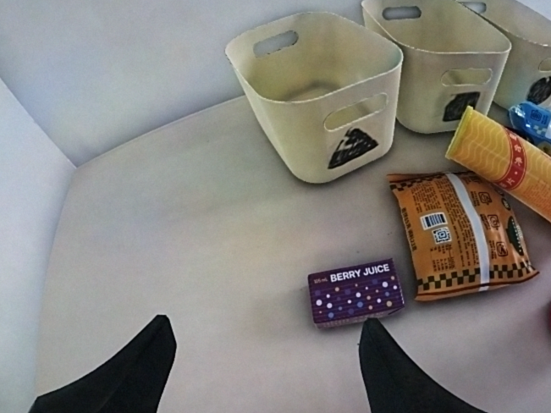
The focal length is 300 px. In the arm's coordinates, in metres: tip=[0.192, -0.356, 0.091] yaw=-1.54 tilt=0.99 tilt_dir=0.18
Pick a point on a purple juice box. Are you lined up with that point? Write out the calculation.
Purple juice box: at (328, 292)
Spot straight below the gripper: (316, 364)
Error right in the picture ≈ 0.018 m
Error up in the picture ≈ 0.065 m
Picture right, in the arm's axes = (cos(yaw), sin(yaw)) = (cos(-1.54), sin(-1.54)) = (0.031, -1.000)
Picture up, in the arm's axes = (-sin(yaw), cos(yaw)) = (1.000, 0.031)
Move = error right × picture right + error up × picture up = 0.018 × (0.031, -1.000) + 0.065 × (1.000, 0.031) = (0.066, -0.016) m
Target = tip + move = (0.192, -0.356) + (0.066, -0.016) = (0.258, -0.372) m
Length of the move = √(0.066² + (-0.016)²) = 0.068 m
Lined up (within 0.02 m)? 0.068 ≥ 0.02, so no
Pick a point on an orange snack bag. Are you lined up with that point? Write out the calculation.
Orange snack bag: at (466, 259)
Spot straight below the gripper: (316, 364)
Error right in the picture ≈ 0.161 m
Error up in the picture ≈ 0.079 m
Picture right, in the arm's axes = (cos(yaw), sin(yaw)) = (cos(-1.54), sin(-1.54)) = (0.031, -1.000)
Picture up, in the arm's axes = (-sin(yaw), cos(yaw)) = (1.000, 0.031)
Move = error right × picture right + error up × picture up = 0.161 × (0.031, -1.000) + 0.079 × (1.000, 0.031) = (0.084, -0.159) m
Target = tip + move = (0.192, -0.356) + (0.084, -0.159) = (0.276, -0.515) m
Length of the move = √(0.084² + (-0.159)²) = 0.180 m
Lined up (within 0.02 m)? 0.180 ≥ 0.02, so no
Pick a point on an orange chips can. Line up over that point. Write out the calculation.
Orange chips can: at (537, 167)
Spot straight below the gripper: (316, 364)
Error right in the picture ≈ 0.265 m
Error up in the picture ≈ 0.150 m
Picture right, in the arm's axes = (cos(yaw), sin(yaw)) = (cos(-1.54), sin(-1.54)) = (0.031, -1.000)
Picture up, in the arm's axes = (-sin(yaw), cos(yaw)) = (1.000, 0.031)
Move = error right × picture right + error up × picture up = 0.265 × (0.031, -1.000) + 0.150 × (1.000, 0.031) = (0.158, -0.260) m
Target = tip + move = (0.192, -0.356) + (0.158, -0.260) = (0.350, -0.616) m
Length of the move = √(0.158² + (-0.260)²) = 0.304 m
Lined up before moving (within 0.02 m)? 0.304 ≥ 0.02, so no
